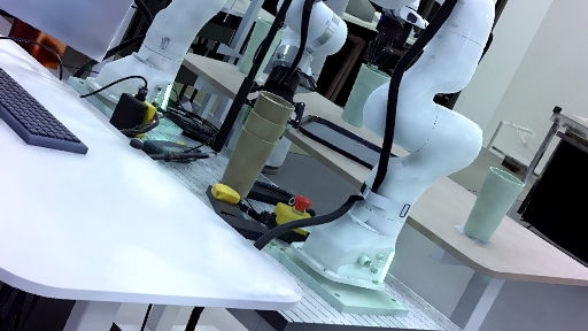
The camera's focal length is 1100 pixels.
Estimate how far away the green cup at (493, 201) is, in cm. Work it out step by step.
Physical size ≈ 17.5 cm
Opposite edges: (476, 238), (508, 173)
Apparent size = √((508 - 476)² + (238 - 173)²) = 72 px
Distance from the camera = focal length · physical size / apparent size = 1100 · 17.5 / 72 = 267.4 cm
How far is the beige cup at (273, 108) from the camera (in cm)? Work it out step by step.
Physical size ≈ 8.6 cm
Opposite edges: (256, 100), (290, 117)
Apparent size = √((290 - 256)² + (117 - 100)²) = 38 px
Distance from the camera = focal length · physical size / apparent size = 1100 · 8.6 / 38 = 248.9 cm
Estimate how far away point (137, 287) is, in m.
1.627
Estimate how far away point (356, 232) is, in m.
2.213
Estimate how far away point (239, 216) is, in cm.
233.5
